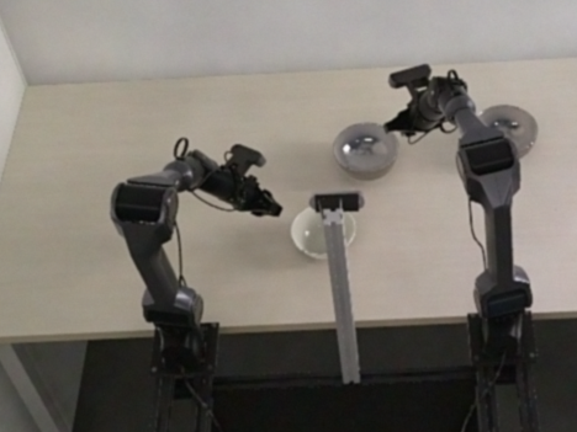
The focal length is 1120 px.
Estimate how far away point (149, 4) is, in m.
2.460
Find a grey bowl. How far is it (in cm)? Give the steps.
Position in the image: (361, 145)
Endpoints: (333, 152), (397, 152)
Apparent size = 397 - 333 = 64 px
Real size ~ 13.9 cm
Distance from the camera = focal length * real size / apparent size = 1120 * 13.9 / 64 = 243.2 cm
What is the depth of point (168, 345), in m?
2.023
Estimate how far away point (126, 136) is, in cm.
251.9
